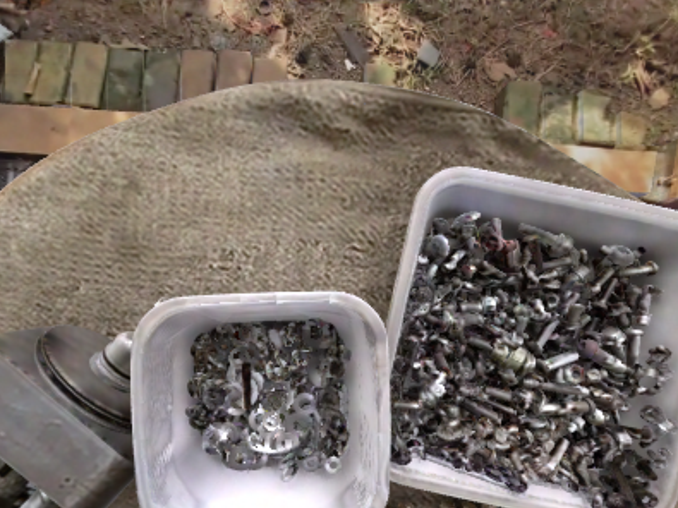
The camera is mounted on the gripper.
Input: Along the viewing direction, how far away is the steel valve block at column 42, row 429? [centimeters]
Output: Roughly 11.5 cm.
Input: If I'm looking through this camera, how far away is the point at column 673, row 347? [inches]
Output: Roughly 7.4 in.
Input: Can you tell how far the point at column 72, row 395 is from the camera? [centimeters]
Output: Roughly 12.1 cm.
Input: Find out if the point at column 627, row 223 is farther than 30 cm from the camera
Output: No.
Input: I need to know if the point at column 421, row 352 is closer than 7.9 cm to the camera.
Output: No.
